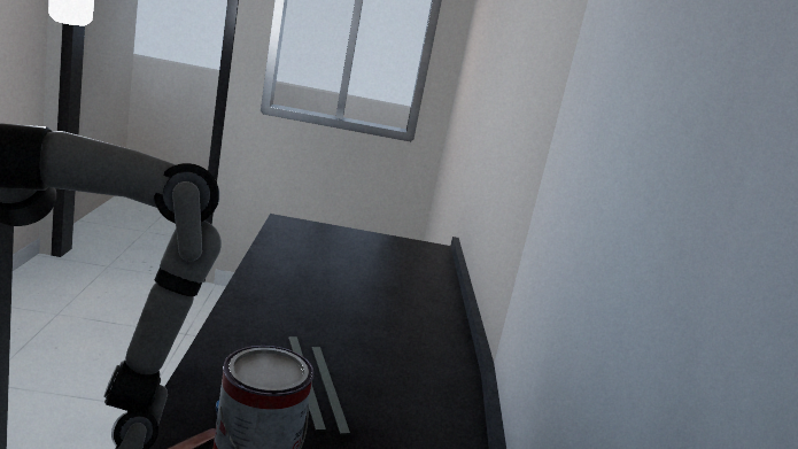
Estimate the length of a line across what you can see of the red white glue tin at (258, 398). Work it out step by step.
Real size ≈ 13.8 cm
Endpoints: (220, 394), (307, 404)
Size in pixels = √((307 − 220)² + (404 − 394)²) = 88 px
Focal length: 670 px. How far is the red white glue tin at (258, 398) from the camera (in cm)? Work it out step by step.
Distance from the camera = focal length × real size / size in pixels = 670 × 13.8 / 88 = 105.1 cm
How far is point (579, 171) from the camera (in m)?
1.17
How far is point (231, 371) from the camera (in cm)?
104.6
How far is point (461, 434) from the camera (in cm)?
137.2
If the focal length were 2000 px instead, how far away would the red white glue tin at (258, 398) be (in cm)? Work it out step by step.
Distance from the camera = focal length × real size / size in pixels = 2000 × 13.8 / 88 = 313.6 cm
